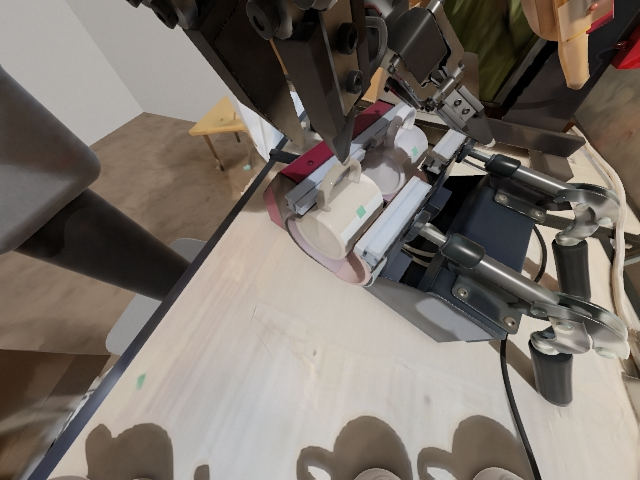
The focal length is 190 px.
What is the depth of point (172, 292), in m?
0.298
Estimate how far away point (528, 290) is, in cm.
15.8
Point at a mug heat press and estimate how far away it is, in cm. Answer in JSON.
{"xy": [452, 251], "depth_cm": 17.6}
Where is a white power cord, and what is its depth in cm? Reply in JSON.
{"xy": [618, 184], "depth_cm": 42.3}
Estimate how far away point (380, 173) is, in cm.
31.3
